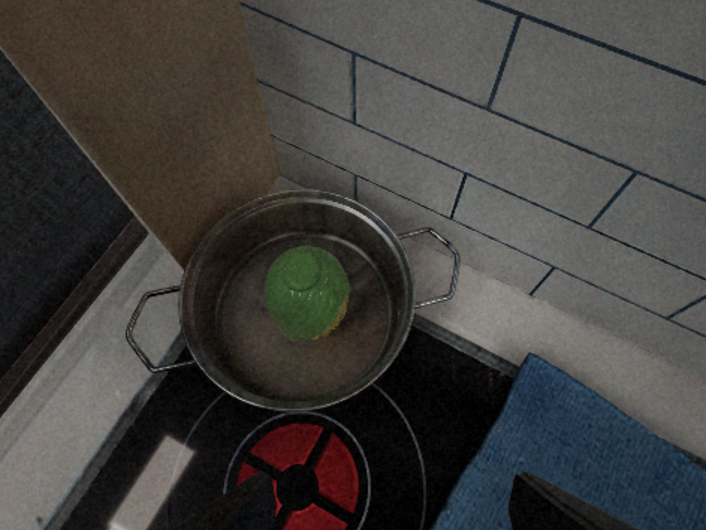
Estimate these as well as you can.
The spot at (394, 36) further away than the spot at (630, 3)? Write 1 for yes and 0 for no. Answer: 1
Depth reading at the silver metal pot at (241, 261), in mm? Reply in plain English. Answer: The picture puts the silver metal pot at (241, 261) at a depth of 263 millimetres.
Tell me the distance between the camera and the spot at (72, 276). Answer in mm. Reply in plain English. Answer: From the viewpoint of this photo, the spot at (72, 276) is 366 millimetres away.
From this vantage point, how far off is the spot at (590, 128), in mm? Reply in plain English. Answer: The depth of the spot at (590, 128) is 154 millimetres.
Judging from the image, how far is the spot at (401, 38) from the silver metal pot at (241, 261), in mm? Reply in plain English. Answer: From the spot at (401, 38) to the silver metal pot at (241, 261) it is 141 millimetres.
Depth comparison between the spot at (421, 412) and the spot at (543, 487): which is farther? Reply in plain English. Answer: Between the spot at (543, 487) and the spot at (421, 412), the one that lies farther from the camera is the spot at (421, 412).
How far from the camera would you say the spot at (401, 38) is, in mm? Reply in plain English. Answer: Seen from the camera, the spot at (401, 38) lies at a depth of 161 millimetres.
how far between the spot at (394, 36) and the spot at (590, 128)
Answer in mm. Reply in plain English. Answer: Straight-line distance, the spot at (394, 36) to the spot at (590, 128): 65 millimetres.
